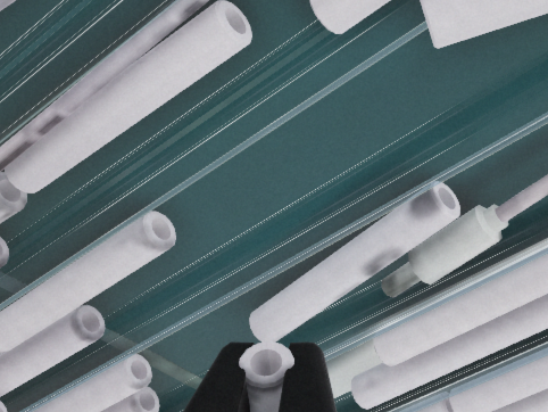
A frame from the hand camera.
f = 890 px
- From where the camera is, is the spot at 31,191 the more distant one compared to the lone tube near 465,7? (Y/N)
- Y
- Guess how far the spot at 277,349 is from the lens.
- approximately 0.095 meters
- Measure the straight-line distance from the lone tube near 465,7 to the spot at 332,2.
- approximately 0.015 meters
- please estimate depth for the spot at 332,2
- approximately 0.094 meters
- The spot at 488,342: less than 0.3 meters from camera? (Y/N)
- Y
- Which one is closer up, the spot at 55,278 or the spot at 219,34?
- the spot at 219,34
